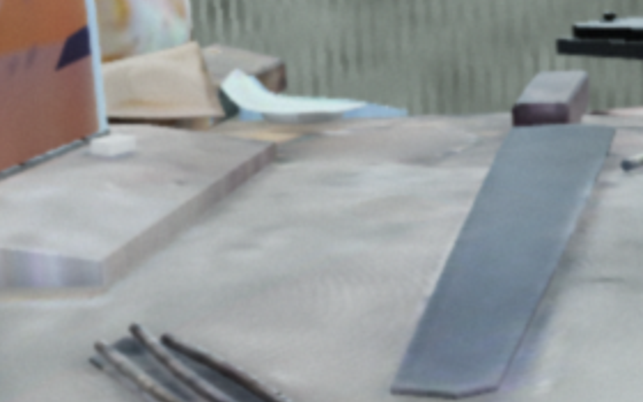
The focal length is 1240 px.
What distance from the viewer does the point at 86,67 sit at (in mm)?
556

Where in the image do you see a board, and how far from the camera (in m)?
[81,226], 0.426 m

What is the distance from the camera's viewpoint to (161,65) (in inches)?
27.66

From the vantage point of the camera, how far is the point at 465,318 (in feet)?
1.063

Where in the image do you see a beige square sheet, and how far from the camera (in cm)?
(127, 86), 66.9 cm

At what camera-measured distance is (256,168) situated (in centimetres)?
55.9

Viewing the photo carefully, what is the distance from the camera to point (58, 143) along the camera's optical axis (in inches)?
20.85

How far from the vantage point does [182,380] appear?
291mm

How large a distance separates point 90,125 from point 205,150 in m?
0.052

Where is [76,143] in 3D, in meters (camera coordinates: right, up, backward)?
(-0.106, 0.025, -0.544)

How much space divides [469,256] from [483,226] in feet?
0.111

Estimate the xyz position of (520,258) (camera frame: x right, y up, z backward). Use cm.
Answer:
(6.0, -1.7, -37.1)

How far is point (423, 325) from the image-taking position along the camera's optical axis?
32.2cm

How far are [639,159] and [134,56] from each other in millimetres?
364

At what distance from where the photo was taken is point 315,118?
68.4cm

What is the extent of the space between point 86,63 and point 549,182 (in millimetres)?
220
